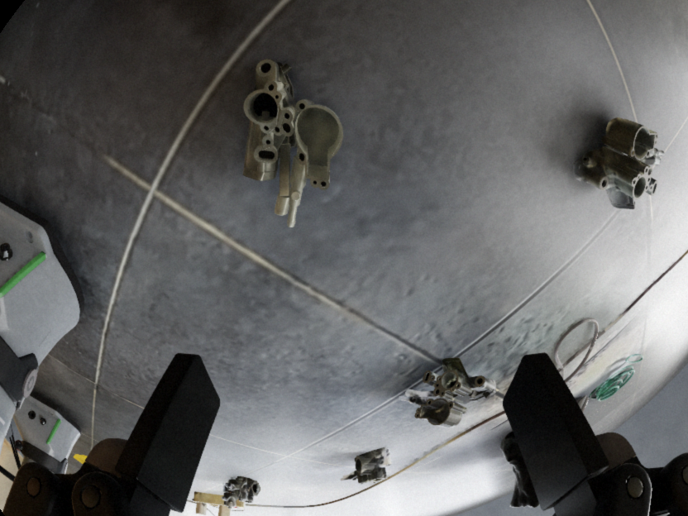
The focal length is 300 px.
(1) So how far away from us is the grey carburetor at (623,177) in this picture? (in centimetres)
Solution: Close to 18.6 cm.
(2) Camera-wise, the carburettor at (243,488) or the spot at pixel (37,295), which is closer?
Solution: The spot at pixel (37,295) is closer.
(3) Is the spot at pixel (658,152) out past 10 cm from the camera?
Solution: yes
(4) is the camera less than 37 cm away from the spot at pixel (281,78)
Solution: yes
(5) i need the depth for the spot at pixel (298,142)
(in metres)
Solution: Maybe 0.171 m.
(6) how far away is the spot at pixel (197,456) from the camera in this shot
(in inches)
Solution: Estimated at 2.3 in.
